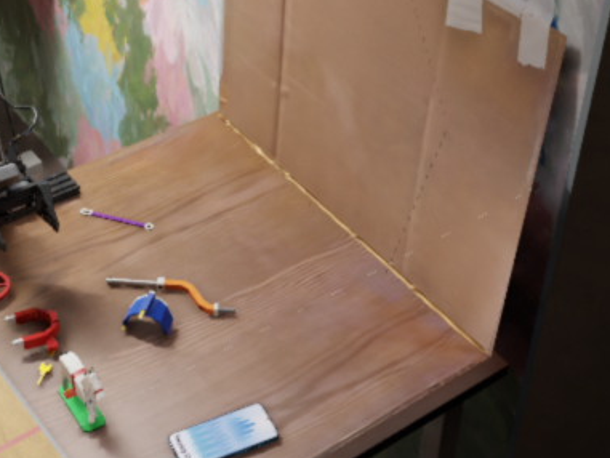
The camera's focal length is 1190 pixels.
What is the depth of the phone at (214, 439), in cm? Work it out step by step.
True size ≈ 15.8 cm
Edges: (174, 455), (270, 419)
Apparent size = √((270 − 174)² + (455 − 419)²) = 103 px
Depth = focal length × true size / apparent size = 1190 × 15.8 / 103 = 182.5 cm
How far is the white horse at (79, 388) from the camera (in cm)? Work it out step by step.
True size ≈ 12.9 cm
Edges: (63, 351), (97, 429)
Apparent size = √((97 − 63)² + (429 − 351)²) = 85 px
Depth = focal length × true size / apparent size = 1190 × 12.9 / 85 = 180.6 cm
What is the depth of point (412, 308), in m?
2.04
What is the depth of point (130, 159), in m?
2.35
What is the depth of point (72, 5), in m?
3.06
